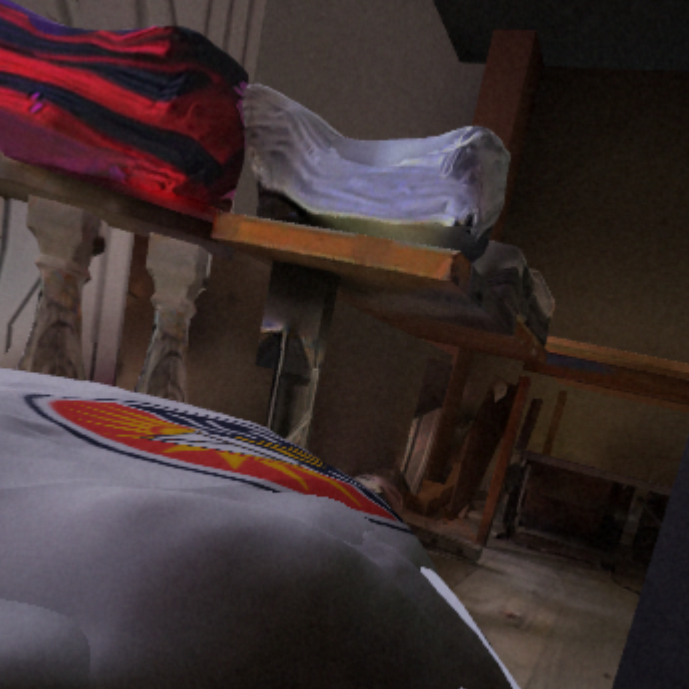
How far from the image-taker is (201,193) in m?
1.19

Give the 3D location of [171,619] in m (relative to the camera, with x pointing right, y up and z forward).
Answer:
(-0.024, -0.040, 0.073)

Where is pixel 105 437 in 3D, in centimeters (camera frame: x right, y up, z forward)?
(-7.4, -3.4, 18.5)

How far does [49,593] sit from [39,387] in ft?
0.78

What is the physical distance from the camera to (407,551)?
0.15 meters

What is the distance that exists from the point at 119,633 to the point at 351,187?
1.08 m

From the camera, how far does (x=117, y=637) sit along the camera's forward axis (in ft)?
0.23

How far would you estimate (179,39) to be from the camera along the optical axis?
1201 mm

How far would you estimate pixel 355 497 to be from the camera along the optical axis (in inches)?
7.16

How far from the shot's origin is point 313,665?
81 millimetres

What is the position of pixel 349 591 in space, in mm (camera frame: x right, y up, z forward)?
(1, -46, 91)

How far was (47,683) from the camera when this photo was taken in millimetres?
59

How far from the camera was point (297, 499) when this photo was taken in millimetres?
154

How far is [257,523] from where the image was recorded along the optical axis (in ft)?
0.31
